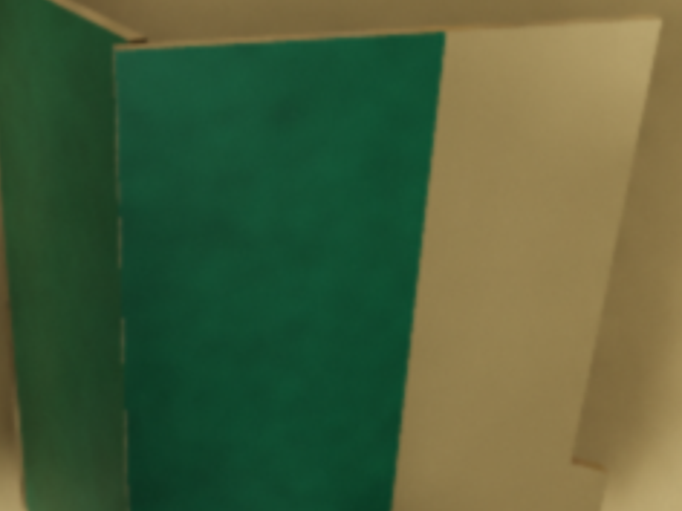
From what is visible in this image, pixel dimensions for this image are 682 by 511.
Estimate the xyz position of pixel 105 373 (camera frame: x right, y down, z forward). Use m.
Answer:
(-0.024, 0.012, 0.108)

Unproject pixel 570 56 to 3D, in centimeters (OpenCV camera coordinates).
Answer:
(1.7, -1.6, 9.5)

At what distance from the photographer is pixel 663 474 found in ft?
0.535

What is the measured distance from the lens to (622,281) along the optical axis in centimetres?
14.8

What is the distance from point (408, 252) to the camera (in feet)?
0.327

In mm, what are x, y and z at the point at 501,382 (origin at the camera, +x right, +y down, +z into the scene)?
(14, 12, 108)

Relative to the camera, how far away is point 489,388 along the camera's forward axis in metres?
0.108

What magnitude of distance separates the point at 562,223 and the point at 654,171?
1.71 inches

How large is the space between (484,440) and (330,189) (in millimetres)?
32

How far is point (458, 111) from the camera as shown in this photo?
0.095 m

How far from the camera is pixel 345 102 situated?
92 millimetres

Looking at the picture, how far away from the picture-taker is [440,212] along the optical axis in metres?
0.099

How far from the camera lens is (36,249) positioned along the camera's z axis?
0.390 ft

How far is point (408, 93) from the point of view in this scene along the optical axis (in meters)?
0.093
